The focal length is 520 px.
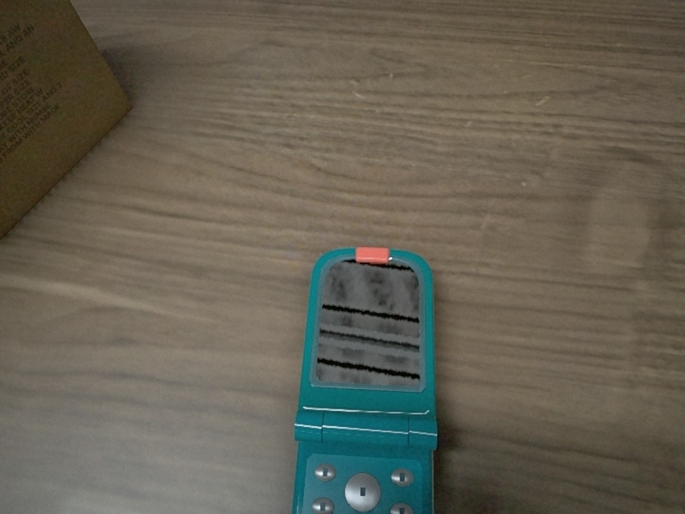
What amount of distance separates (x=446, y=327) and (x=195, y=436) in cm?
11.4

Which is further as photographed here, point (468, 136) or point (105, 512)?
point (468, 136)

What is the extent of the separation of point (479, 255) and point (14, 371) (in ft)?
0.70

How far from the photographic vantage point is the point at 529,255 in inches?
9.37

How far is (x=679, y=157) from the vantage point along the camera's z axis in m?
0.26

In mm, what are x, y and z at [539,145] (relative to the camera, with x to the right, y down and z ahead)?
(100, -57, 264)

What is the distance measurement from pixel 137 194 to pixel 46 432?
0.382 feet

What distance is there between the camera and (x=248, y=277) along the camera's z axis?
240mm

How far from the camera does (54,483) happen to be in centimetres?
20.5

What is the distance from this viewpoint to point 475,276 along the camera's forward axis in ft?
0.77

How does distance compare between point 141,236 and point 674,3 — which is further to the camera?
point 674,3

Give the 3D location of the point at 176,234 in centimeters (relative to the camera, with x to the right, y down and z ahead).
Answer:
(-8.1, -1.1, 25.2)

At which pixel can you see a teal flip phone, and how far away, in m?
[359,292], 0.209 m

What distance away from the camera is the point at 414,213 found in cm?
25.0

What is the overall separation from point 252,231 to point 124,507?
0.13 m

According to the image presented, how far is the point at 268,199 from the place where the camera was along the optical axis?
25.8 centimetres

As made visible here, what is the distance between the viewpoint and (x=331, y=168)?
264 mm

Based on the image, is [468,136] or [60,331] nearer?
[60,331]
